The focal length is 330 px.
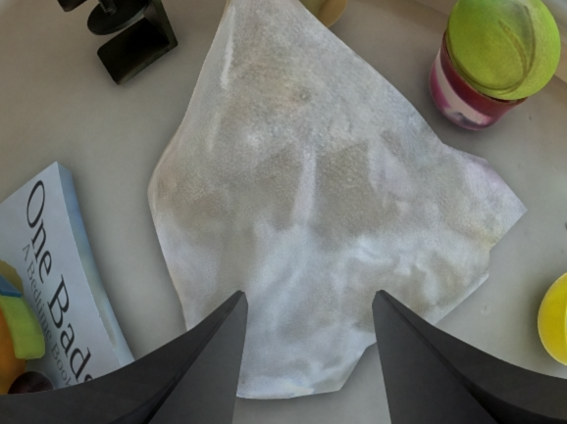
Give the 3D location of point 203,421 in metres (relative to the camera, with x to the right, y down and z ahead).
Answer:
(-0.019, 0.050, 0.065)

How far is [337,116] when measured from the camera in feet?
0.44

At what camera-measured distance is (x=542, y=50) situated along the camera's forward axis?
96 millimetres

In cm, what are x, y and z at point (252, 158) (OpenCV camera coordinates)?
(-1.3, -2.3, 13.7)

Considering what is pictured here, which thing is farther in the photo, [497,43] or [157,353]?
[497,43]

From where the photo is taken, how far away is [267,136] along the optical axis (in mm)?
133

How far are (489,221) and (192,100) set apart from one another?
165 mm

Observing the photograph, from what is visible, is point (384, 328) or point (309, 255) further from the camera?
point (309, 255)

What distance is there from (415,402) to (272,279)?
0.08 metres

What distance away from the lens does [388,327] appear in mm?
95

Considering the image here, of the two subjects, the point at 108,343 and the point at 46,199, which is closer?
the point at 108,343

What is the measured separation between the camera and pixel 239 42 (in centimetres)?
12.4

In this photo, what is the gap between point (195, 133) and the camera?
142mm

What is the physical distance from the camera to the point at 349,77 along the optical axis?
0.446 ft

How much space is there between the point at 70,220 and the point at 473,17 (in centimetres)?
22.0

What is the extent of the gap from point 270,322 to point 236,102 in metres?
0.09

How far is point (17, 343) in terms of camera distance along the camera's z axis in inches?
4.21
